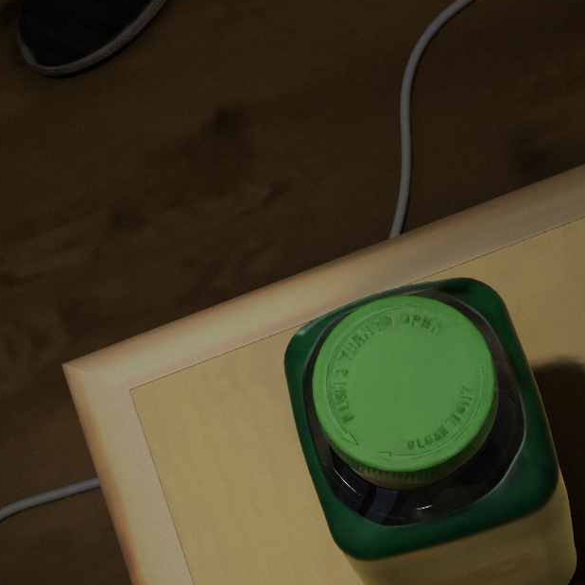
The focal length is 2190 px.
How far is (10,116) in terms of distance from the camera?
1838mm

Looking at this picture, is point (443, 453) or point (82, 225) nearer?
point (443, 453)

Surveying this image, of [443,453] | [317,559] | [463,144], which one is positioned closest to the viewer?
[443,453]

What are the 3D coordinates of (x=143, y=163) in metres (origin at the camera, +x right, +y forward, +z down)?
(-0.123, 1.804, -0.107)

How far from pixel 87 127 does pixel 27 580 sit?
0.383 meters

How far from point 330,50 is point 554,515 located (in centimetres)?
110.9

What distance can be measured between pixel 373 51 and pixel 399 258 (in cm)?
91.0

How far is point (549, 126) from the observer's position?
69.15 inches

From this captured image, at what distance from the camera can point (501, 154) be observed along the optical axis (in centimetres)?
175.5

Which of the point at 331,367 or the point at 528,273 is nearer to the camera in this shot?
the point at 331,367

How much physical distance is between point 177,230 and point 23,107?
17.9 centimetres

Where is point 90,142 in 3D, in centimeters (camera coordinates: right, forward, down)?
(-16.8, 181.8, -12.5)

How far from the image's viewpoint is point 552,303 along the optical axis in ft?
2.934

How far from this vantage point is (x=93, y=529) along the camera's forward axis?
1711 mm

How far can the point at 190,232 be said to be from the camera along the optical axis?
1778 mm

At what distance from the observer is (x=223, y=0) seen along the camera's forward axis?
1.840 m

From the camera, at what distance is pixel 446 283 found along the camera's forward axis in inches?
28.83

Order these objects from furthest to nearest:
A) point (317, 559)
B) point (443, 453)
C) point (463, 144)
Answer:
point (463, 144) → point (317, 559) → point (443, 453)

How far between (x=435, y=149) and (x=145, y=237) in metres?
0.246

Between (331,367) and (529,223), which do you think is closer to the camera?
(331,367)

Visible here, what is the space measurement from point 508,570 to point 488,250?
0.168 m

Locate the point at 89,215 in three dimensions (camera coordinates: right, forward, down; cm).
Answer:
(-16.7, 179.7, -6.4)

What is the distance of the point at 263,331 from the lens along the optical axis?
35.86 inches
